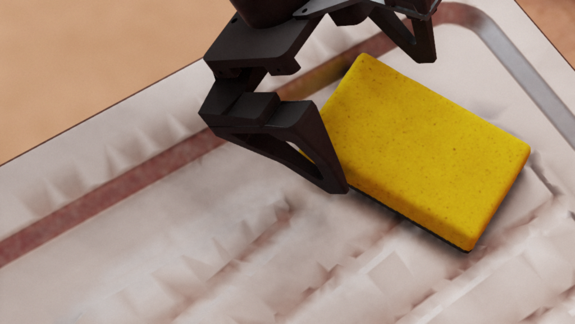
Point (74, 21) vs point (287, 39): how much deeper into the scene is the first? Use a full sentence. Measured from the camera, point (74, 21) sits behind point (287, 39) by 108.8 cm.
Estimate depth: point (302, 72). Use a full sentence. Relative to the camera, point (302, 72) sits at a depth of 109.3 cm.
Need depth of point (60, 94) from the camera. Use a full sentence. By my estimate, point (60, 94) is 202.3 cm from the camera.
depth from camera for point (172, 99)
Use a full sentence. The z-distance from the camera to point (172, 99) is 107.5 cm.
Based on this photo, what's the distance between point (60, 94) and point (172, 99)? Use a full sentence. From point (60, 94) to point (172, 99) it is 96.5 cm.
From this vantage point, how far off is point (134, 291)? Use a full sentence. Relative to the camera, point (134, 291) sits at a depth of 102.3 cm.
